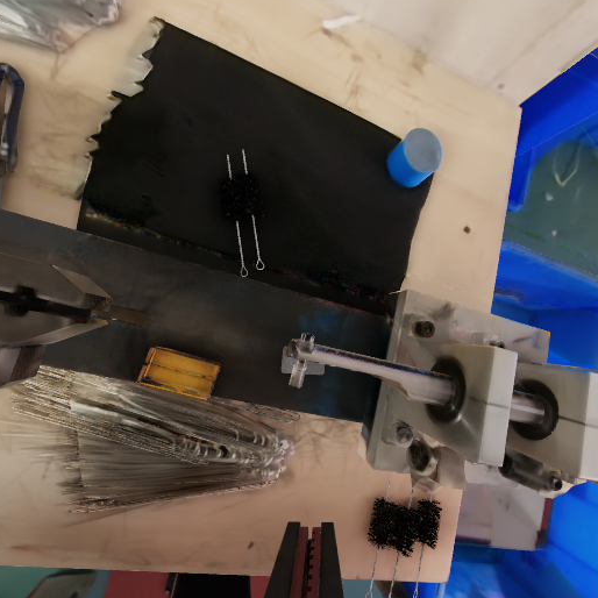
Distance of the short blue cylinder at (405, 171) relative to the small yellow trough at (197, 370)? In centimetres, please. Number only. 28.6
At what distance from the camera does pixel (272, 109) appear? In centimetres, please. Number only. 33.2
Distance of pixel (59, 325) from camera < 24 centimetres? Yep
